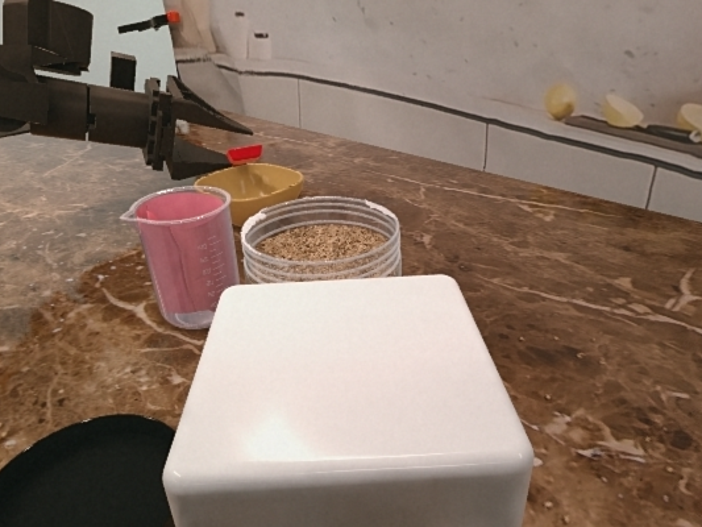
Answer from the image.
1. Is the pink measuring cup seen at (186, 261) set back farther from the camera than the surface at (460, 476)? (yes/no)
Yes.
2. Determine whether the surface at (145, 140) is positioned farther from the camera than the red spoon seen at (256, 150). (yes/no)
Yes.
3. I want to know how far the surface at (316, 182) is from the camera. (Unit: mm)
585 mm.
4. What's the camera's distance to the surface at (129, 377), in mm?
297 mm.
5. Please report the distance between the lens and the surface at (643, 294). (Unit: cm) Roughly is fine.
36 cm.
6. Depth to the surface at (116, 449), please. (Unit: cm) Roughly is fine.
25 cm.
